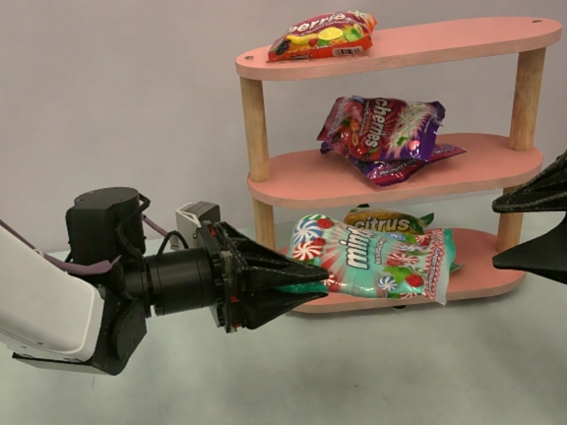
**which is deeper the teal candy bag seen at (348, 248) or the purple candy bag seen at (354, 119)
Answer in a sentence.**
The purple candy bag, it's more distant.

**How wide does the purple candy bag seen at (354, 119) measure? Tell me briefly.**
Something like 14.6 centimetres.

